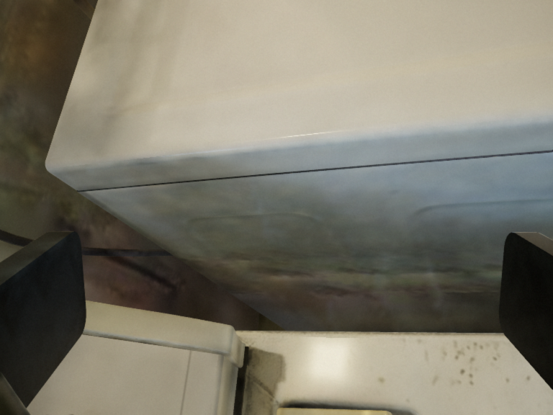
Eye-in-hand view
the surface at (380, 259) / the surface at (53, 331) distance - 43.3 cm
the surface at (380, 259) camera depth - 50.2 cm
the surface at (209, 91) observed depth - 37.4 cm
